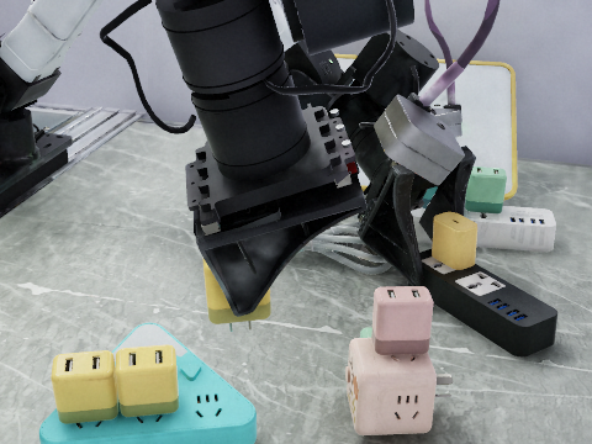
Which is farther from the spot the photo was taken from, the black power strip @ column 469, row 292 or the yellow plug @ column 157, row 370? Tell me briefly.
I think the black power strip.
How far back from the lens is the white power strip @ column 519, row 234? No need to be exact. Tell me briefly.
The camera is 36 inches from the white power strip @ column 519, row 234.
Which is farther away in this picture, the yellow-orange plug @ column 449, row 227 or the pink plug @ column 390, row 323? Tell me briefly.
The yellow-orange plug is deeper.
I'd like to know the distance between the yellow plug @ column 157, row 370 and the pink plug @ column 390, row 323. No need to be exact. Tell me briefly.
~7 inches
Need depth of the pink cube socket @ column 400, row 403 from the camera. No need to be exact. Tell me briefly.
That's 24 inches.
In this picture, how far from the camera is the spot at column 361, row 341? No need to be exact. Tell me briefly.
Maybe 25 inches.
